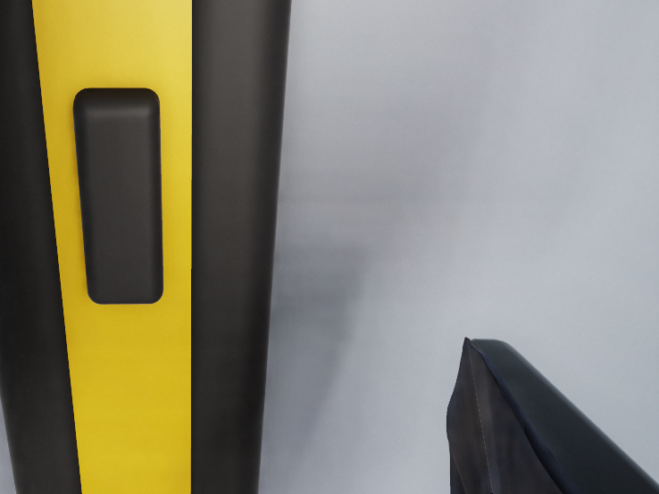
Q1. left or right for pixel (8,355)
A1. Left

Q2. Pixel (47,170) sideways from the fingers: how far? A rough figure will do.
A2. Left: 1 cm

Q3. What is the fingertip distance to pixel (192,489)? A rough figure will do.
A3. ~3 cm

